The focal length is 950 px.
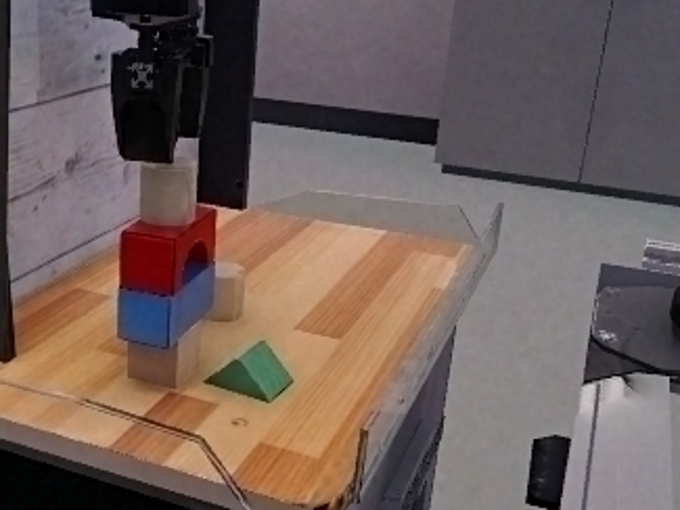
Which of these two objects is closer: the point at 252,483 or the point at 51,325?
the point at 252,483

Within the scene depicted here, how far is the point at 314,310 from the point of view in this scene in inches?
23.85

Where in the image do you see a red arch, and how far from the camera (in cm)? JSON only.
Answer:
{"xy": [151, 262], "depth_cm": 44.9}

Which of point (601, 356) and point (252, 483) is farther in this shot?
point (601, 356)

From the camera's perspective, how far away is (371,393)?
50.6 centimetres

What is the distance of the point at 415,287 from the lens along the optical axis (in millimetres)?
662

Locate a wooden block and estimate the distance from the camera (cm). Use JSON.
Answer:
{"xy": [157, 371], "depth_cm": 48.5}

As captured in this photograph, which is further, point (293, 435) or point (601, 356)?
point (601, 356)

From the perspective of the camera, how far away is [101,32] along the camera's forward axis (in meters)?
0.613

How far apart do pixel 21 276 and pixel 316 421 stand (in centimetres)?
22.4

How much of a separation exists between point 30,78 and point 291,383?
0.239m

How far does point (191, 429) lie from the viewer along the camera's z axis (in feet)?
1.475

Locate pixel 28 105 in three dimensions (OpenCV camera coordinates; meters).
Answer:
(-0.187, -0.090, 0.547)

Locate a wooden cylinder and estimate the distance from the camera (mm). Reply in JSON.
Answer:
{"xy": [174, 189], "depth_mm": 454}

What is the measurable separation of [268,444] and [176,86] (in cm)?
17.1

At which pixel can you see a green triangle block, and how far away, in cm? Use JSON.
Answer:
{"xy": [262, 366], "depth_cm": 49.4}

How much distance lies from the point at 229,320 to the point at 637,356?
22.6cm

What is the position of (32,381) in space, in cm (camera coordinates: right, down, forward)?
(-16.0, 6.6, 47.6)

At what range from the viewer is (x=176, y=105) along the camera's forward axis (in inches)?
16.51

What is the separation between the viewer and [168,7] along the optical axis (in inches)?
16.74

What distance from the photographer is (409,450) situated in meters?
0.644
